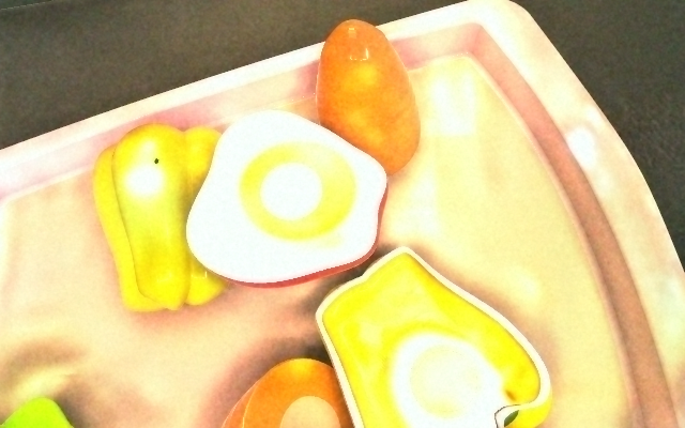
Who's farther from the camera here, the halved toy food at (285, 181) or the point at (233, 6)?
the point at (233, 6)
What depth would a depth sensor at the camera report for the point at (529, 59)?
16.2 centimetres
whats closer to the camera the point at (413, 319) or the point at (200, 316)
the point at (413, 319)
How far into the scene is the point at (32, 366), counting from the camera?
15.9 centimetres
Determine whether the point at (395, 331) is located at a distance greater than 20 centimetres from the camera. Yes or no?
no
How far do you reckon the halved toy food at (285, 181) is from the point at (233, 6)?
9.8 centimetres
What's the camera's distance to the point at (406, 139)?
15.9 centimetres
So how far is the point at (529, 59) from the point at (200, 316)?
13.2 centimetres
